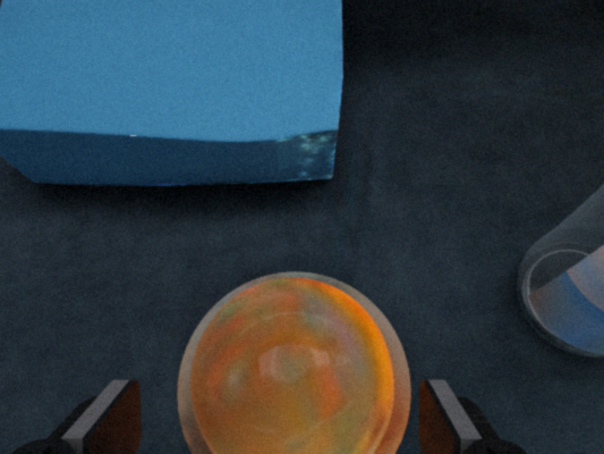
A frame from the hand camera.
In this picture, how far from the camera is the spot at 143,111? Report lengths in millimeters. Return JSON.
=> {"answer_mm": 194}
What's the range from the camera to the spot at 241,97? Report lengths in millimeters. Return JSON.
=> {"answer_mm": 195}
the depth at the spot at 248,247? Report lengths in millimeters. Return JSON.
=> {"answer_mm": 228}
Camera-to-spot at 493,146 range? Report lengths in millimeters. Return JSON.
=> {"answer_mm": 245}
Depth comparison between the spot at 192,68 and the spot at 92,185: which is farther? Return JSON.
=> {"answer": "spot at 92,185"}
